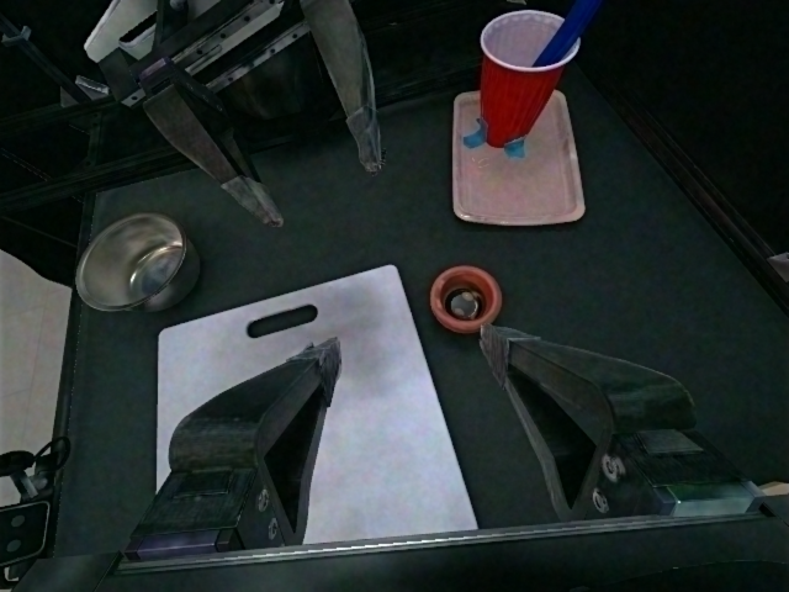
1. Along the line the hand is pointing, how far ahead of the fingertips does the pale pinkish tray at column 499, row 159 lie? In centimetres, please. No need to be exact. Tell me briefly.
31cm.
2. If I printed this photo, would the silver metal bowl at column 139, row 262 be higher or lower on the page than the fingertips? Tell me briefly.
The silver metal bowl at column 139, row 262 is higher in the photo.
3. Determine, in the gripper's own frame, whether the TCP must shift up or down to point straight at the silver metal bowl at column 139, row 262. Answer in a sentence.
In the gripper's frame, the vertical direction toward the silver metal bowl at column 139, row 262 is down.
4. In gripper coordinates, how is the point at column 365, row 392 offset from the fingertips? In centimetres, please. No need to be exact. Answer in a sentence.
The fingertips need to go 3cm to the left, 14cm down and 11cm forward.
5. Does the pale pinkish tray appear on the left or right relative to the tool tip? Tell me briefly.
Right!
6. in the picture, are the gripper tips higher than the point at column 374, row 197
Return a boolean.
False.
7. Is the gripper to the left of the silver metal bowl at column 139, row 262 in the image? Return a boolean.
False
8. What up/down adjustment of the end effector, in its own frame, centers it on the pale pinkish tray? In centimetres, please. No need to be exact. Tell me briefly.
Just 5cm up.
